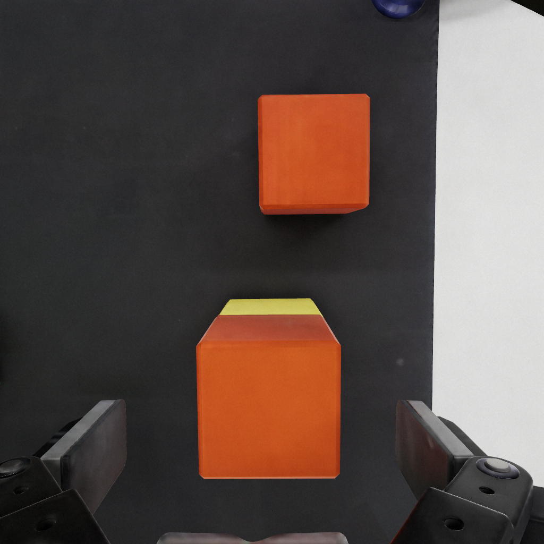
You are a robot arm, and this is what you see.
farther from lens, the red cube located at 265,373 or the surface at 537,221: The surface at 537,221
farther from lens, the surface at 99,487 or the surface at 270,159: The surface at 270,159
farther from lens, the surface at 154,402 or the surface at 536,518: The surface at 154,402
